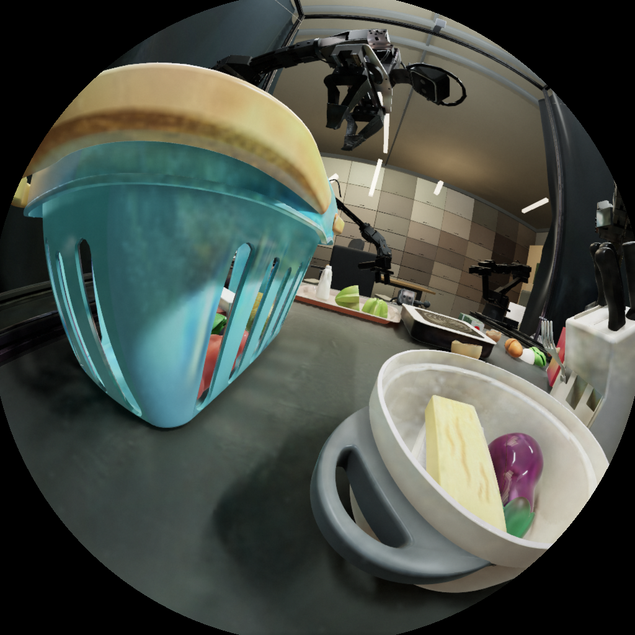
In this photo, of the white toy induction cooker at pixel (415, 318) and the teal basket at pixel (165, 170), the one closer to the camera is the teal basket.
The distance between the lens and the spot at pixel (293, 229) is 110 mm.
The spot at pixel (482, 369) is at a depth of 107 mm.
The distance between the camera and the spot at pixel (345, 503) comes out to 72 mm.
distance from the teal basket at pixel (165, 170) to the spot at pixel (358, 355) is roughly 223 mm
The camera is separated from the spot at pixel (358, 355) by 230 mm.
